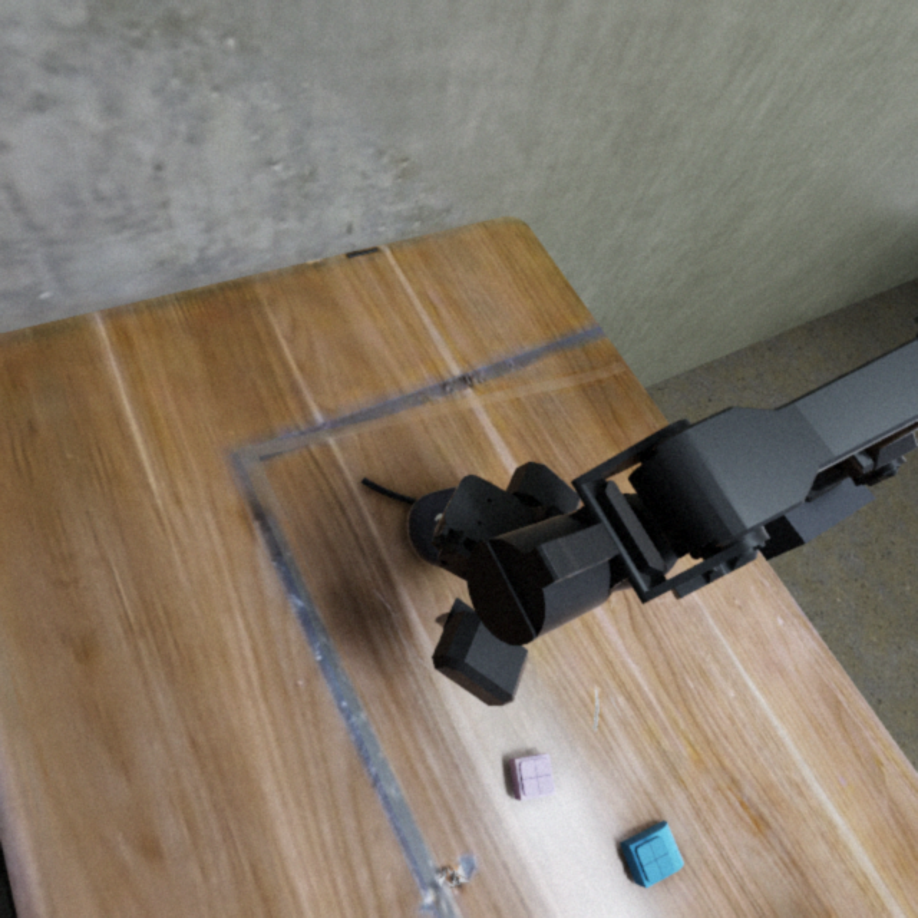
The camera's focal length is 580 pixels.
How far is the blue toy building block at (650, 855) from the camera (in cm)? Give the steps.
True size ≈ 4.4 cm
Edges: (629, 866), (675, 844)
Size in pixels = √((675 − 629)² + (866 − 844)²) = 51 px
Distance = focal length × true size ÷ size in pixels = 580 × 4.4 ÷ 51 = 50.0 cm
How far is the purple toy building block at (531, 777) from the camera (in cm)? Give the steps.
True size ≈ 3.6 cm
Edges: (512, 780), (552, 774)
Size in pixels = √((552 − 512)² + (780 − 774)²) = 40 px
Distance = focal length × true size ÷ size in pixels = 580 × 3.6 ÷ 40 = 52.2 cm
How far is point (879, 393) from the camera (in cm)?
31.2
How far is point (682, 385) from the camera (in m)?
1.93
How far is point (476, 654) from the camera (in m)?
0.38
